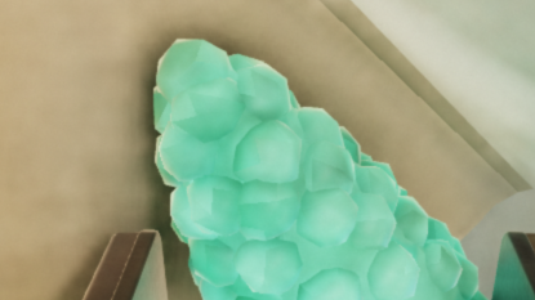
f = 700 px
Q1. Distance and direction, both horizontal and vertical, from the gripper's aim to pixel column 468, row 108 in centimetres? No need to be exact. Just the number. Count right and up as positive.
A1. [2, 2]

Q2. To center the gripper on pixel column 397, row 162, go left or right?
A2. right

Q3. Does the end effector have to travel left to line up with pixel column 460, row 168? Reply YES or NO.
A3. NO.

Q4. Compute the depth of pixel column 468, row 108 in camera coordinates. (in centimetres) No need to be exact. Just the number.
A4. 12

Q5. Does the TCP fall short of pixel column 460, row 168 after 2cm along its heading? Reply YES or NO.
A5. YES.

